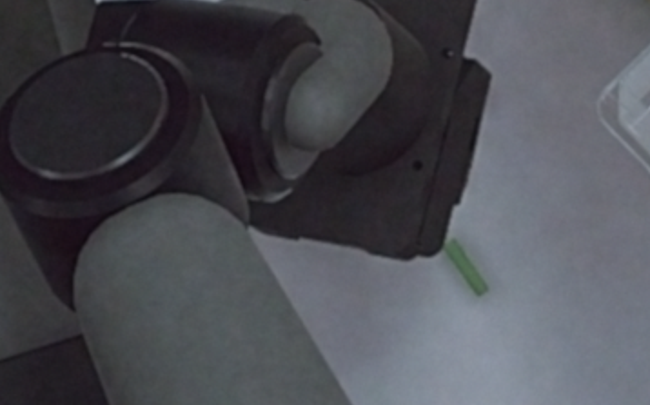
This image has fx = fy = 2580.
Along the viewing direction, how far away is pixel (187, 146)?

0.716 meters.

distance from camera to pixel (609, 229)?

1.016 meters.

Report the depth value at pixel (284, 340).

0.673 meters.

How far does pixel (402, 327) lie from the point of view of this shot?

1.015 meters.

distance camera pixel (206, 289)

0.681 meters.

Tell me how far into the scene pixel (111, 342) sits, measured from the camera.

0.688 meters.

